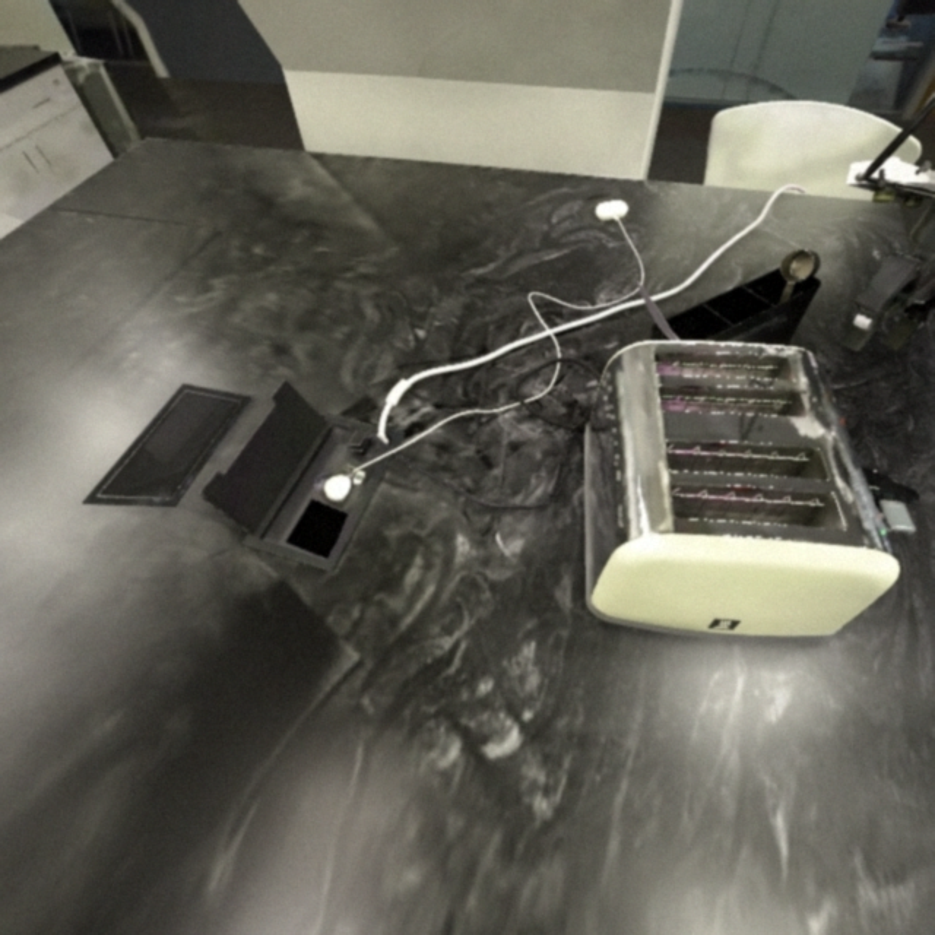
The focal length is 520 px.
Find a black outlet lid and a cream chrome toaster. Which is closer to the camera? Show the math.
Black outlet lid: pixel (271, 456), depth ≈ 69.1 cm
Cream chrome toaster: pixel (777, 494), depth ≈ 46.6 cm
Depths: 46.6 < 69.1
Answer: cream chrome toaster
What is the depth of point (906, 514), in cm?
47.8
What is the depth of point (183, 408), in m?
0.803
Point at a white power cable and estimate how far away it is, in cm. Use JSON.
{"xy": [395, 393], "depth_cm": 74.6}
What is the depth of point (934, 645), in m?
0.540
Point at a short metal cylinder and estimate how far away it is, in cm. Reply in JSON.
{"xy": [791, 263], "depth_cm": 74.2}
